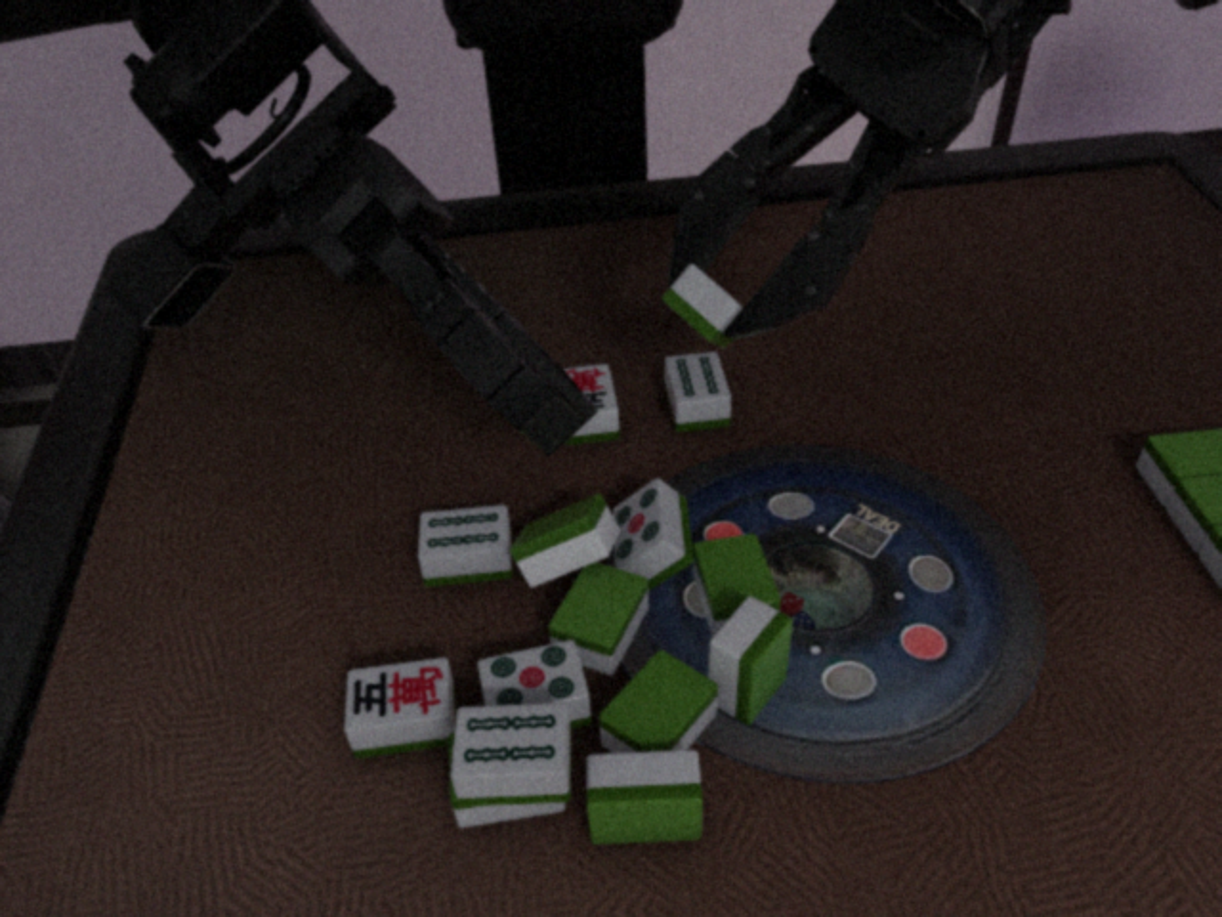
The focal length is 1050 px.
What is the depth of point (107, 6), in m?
0.55
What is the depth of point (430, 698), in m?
0.50
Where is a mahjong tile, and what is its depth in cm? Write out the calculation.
Location: (569, 547)
Endpoints: (515, 562), (614, 519)
Size in pixels = √((614 − 515)² + (562 − 519)²) = 108 px
Physical size ≈ 5.9 cm
Depth = focal length × physical size ÷ size in pixels = 1050 × 5.9 ÷ 108 = 57.4 cm
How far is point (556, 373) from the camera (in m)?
0.57
